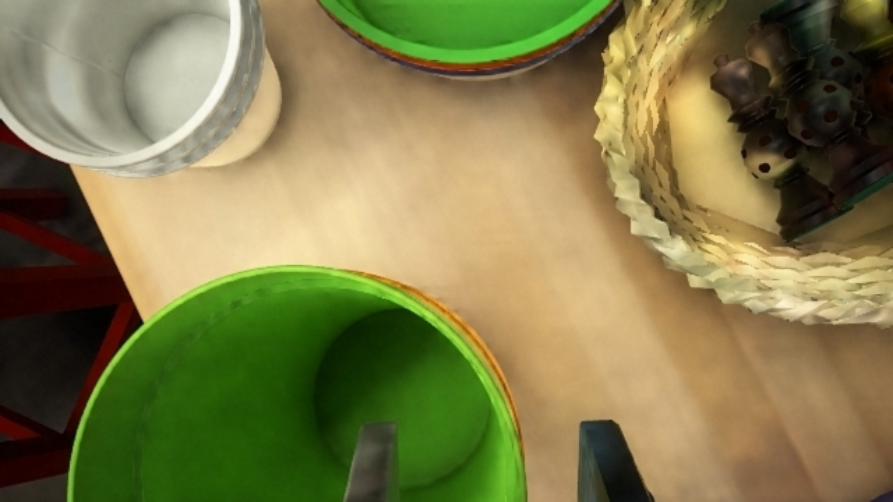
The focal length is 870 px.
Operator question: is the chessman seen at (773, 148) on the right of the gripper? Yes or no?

yes

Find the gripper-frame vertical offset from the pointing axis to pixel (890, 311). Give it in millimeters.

down 16 millimeters

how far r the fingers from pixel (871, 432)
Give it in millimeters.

230 millimeters

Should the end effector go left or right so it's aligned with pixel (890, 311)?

right

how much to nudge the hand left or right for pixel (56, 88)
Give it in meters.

left 0.135 meters

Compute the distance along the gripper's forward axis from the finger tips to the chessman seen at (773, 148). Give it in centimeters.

16.8 centimeters

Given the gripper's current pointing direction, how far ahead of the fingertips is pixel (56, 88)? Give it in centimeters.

15.2 centimeters

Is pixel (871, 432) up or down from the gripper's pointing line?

down

